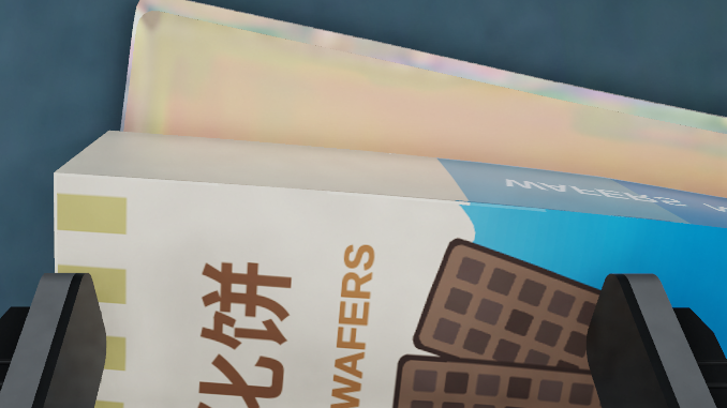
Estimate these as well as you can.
<question>Exercise: find the lateral displacement from the fingertips to the beige spiral notebook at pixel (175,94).
[a] right by 4cm [b] left by 4cm</question>
<answer>[b] left by 4cm</answer>
<question>How far do I need to slide sideways to line up with pixel (163,392)?
[a] left by 4cm [b] right by 4cm</question>
<answer>[a] left by 4cm</answer>
<question>How far left or right should I steer the arm to line up with pixel (236,404)?
[a] right by 2cm [b] left by 2cm</question>
<answer>[b] left by 2cm</answer>
